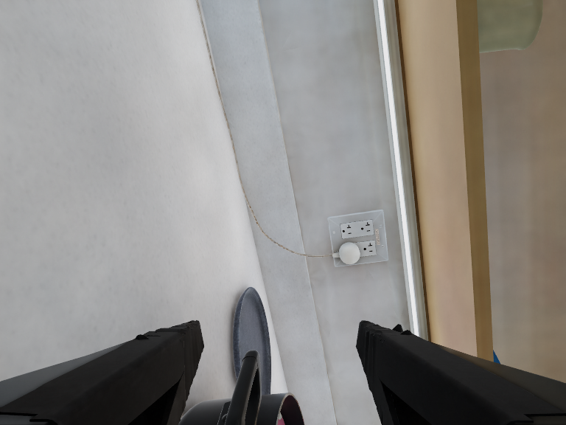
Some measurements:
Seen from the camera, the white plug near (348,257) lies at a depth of 749 mm.
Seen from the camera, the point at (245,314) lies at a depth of 621 mm.
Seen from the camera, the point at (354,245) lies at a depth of 758 mm.
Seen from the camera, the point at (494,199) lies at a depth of 694 mm.
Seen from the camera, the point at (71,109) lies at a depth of 274 mm.
